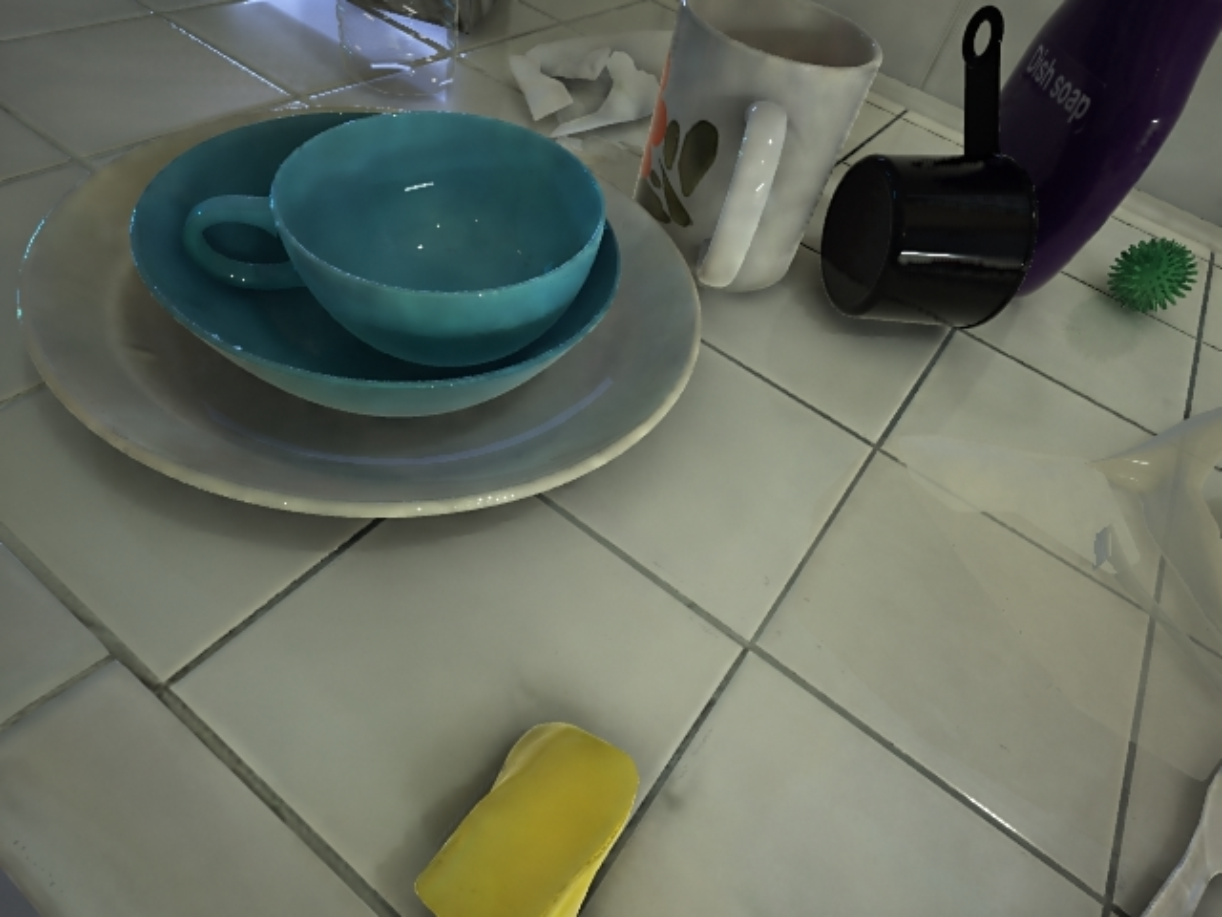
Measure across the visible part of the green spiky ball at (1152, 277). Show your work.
Physical span ~ 3.2 cm
Edge pixels: (1147, 244), (1157, 304)
Span in the image = sqrt((1157 - 1147)**2 + (304 - 244)**2) = 61 px
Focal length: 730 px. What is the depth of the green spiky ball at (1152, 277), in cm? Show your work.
Distance from the camera = focal length * physical span / span in the image = 730 * 3.2 / 61 = 38.3 cm
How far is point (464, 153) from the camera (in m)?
0.266
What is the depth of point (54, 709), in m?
0.169
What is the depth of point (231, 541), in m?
0.207
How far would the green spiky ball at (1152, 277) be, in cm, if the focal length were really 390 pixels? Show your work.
Distance from the camera = focal length * physical span / span in the image = 390 * 3.2 / 61 = 20.5 cm
